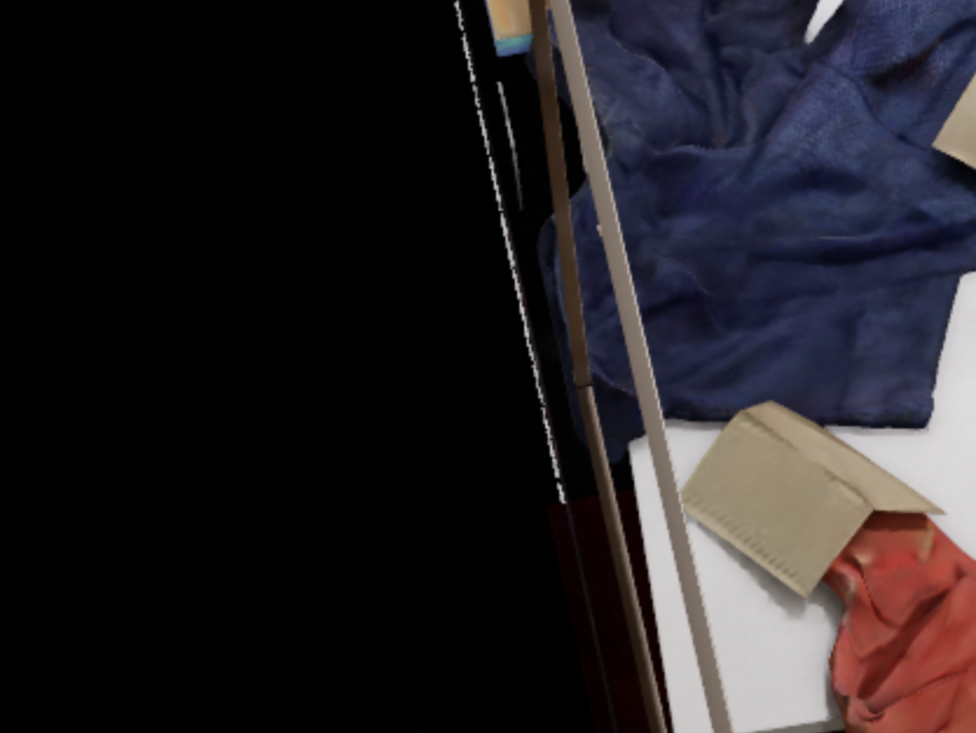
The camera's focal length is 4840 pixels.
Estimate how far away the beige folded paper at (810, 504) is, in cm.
458.2
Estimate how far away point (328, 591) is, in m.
5.121
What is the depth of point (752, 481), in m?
4.332
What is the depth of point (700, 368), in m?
4.418
